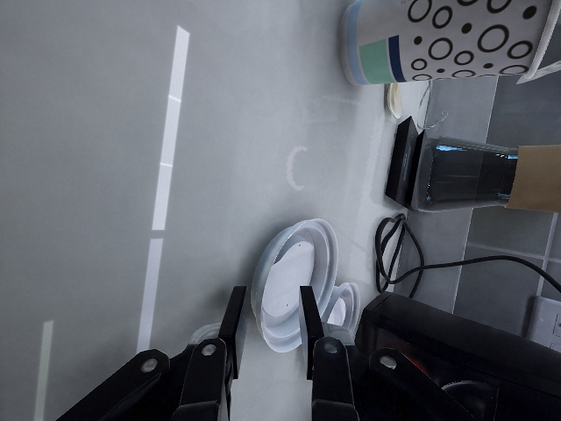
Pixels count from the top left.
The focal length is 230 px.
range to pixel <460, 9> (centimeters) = 12.7
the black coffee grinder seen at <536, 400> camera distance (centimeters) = 23.2
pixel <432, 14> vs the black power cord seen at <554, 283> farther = black power cord seen at <554, 283>
